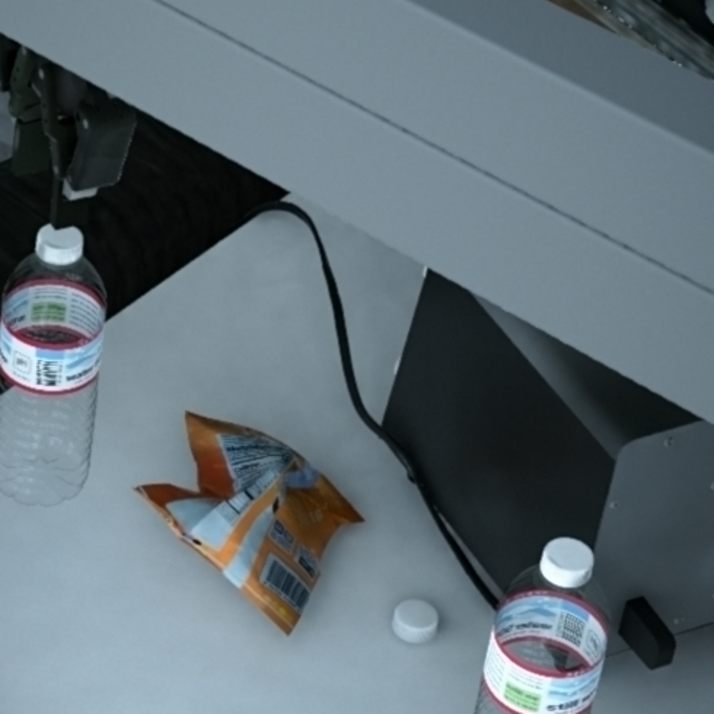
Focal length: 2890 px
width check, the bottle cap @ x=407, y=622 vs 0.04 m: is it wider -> no
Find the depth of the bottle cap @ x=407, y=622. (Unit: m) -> approximately 1.75 m
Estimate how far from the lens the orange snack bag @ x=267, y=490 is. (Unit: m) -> approximately 1.75 m
